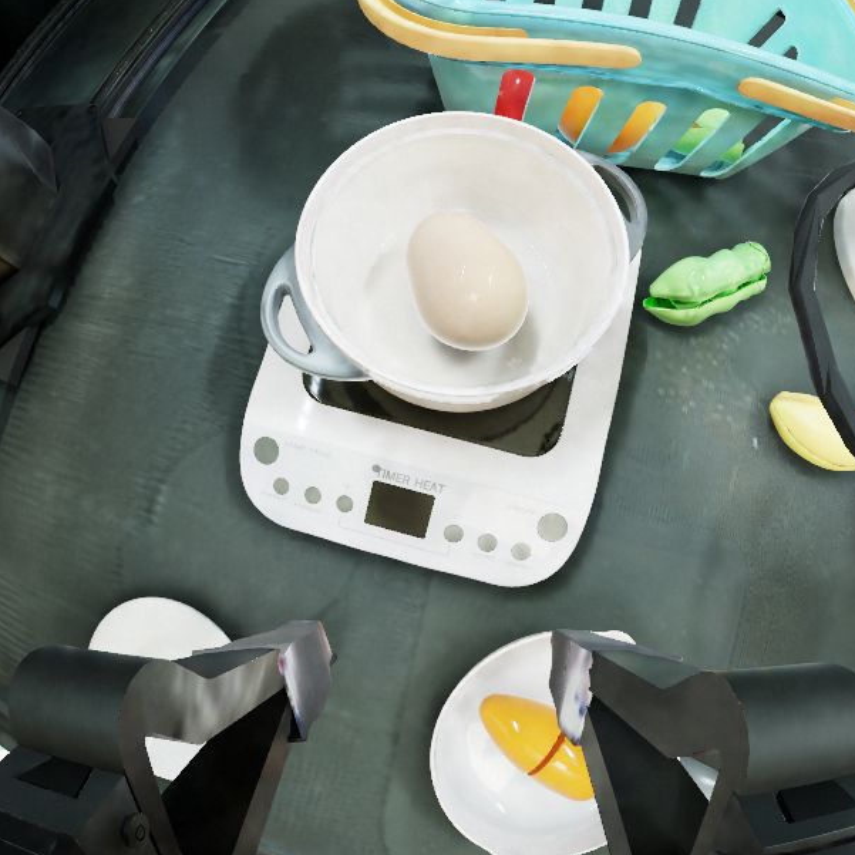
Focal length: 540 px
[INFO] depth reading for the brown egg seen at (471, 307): 18.2 centimeters
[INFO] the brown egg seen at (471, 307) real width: 4.2 centimeters
